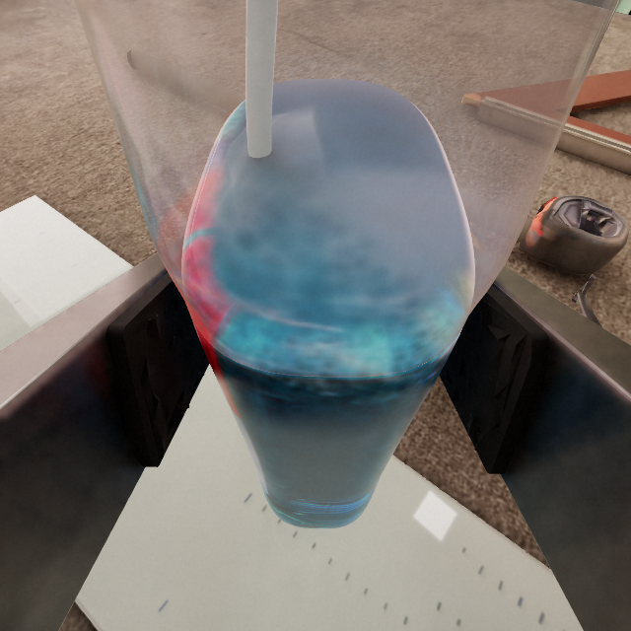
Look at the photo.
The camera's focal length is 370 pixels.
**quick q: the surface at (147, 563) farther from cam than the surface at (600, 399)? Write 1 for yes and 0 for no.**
1

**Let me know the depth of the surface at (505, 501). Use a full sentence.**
In this image, the depth of the surface at (505, 501) is roughly 20.0 cm.

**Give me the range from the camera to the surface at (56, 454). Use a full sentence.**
As far as I can tell, the surface at (56, 454) is 3.4 cm from the camera.

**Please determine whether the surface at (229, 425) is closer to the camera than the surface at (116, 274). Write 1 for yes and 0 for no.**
1

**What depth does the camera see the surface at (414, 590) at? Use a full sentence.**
The z-distance from the camera to the surface at (414, 590) is 17.1 cm.

